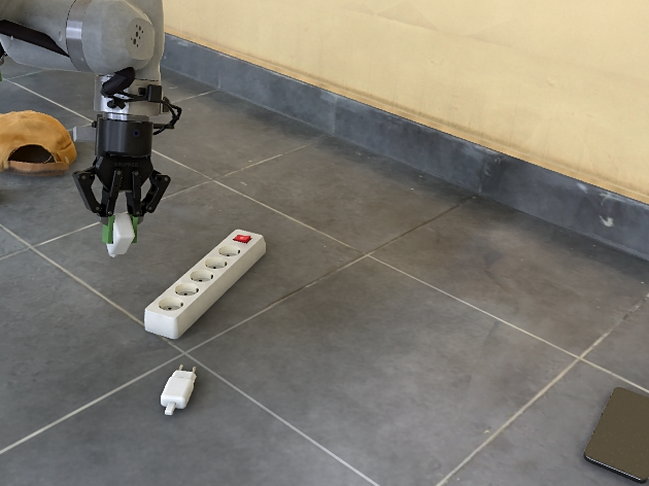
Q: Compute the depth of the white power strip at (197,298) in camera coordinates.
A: 1.22 m
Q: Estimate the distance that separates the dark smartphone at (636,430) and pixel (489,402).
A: 0.18 m
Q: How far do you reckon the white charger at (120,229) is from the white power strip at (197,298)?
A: 0.16 m
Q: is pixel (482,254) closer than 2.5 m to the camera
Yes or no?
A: Yes
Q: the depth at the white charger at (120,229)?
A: 1.15 m
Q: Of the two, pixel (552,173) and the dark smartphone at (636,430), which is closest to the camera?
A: The dark smartphone at (636,430)
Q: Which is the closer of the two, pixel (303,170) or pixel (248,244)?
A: Pixel (248,244)
